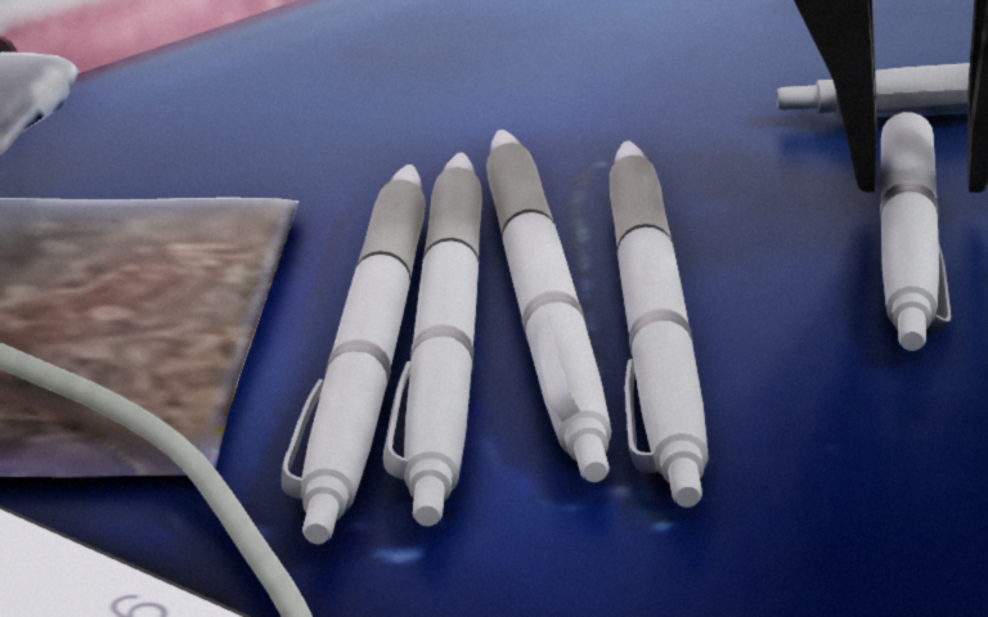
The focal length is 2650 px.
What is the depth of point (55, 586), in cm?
43.4
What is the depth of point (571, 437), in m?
0.470
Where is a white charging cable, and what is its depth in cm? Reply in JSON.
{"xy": [66, 387], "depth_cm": 49.1}
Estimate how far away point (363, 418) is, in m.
0.476
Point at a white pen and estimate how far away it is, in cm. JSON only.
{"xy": [440, 298], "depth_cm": 51.2}
